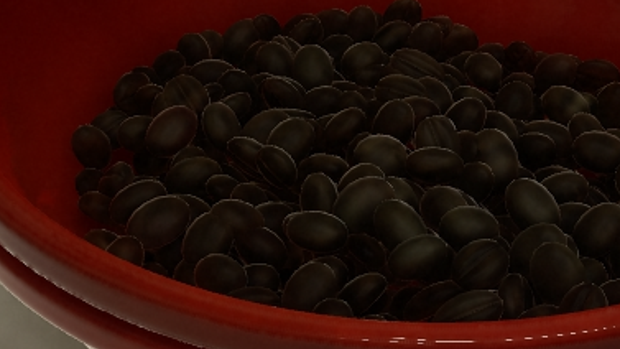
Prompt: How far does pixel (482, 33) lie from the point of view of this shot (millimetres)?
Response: 333 millimeters

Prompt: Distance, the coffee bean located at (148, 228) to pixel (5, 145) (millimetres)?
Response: 28 millimeters

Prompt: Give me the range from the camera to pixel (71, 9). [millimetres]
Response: 298 millimeters

